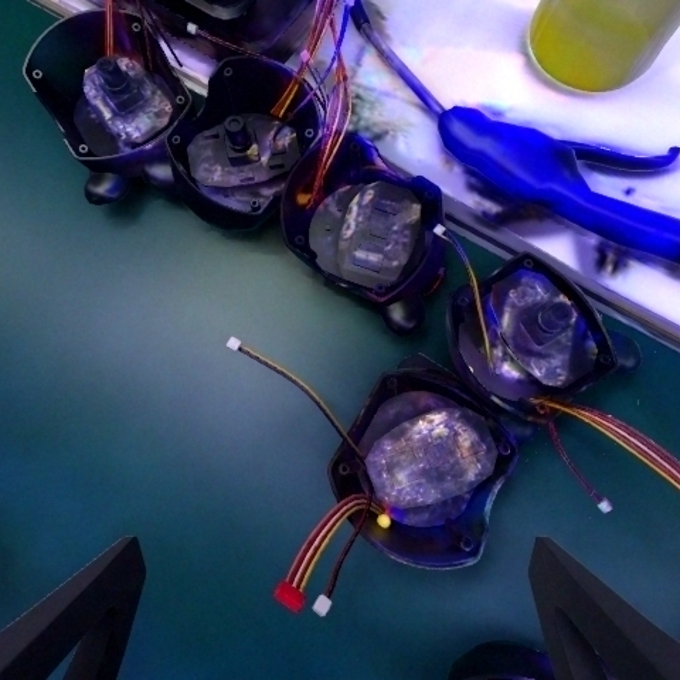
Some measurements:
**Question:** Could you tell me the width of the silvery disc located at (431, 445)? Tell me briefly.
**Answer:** Roughly 0.041 meters.

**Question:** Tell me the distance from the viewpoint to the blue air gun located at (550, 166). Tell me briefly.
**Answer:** The camera is 0.260 meters from the blue air gun located at (550, 166).

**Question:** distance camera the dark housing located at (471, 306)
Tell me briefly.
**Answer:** 0.256 meters, roughly.

